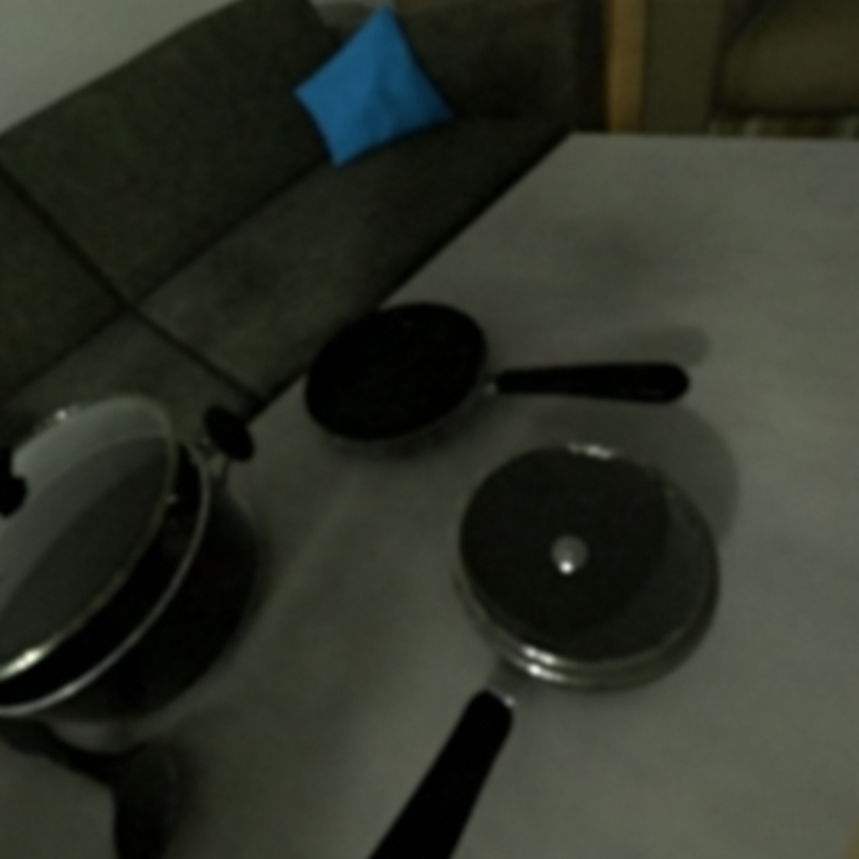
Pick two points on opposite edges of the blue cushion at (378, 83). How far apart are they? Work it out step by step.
Actual span ≈ 24.8 cm
Endpoints: (317, 120), (416, 62)
Span in the image = √((416 − 317)² + (120 − 62)²) = 115 px
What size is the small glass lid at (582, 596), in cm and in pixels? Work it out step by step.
Actual span ≈ 14.7 cm
Endpoints: (582, 442), (582, 685)
Span in the image = 685 − 442 = 243 px
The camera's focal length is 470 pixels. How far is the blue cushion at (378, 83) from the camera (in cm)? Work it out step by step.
Distance = focal length × actual span ÷ span in the image = 470 × 24.8 ÷ 115 = 101.4 cm
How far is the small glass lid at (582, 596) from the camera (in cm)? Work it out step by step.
Distance = focal length × actual span ÷ span in the image = 470 × 14.7 ÷ 243 = 28.4 cm
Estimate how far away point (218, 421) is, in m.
0.43
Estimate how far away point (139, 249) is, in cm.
99.6
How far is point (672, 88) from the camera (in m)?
0.91
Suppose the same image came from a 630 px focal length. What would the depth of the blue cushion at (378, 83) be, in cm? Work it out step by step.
Distance = focal length × actual span ÷ span in the image = 630 × 24.8 ÷ 115 = 135.9 cm
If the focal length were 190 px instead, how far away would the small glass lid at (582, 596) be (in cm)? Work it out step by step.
Distance = focal length × actual span ÷ span in the image = 190 × 14.7 ÷ 243 = 11.5 cm
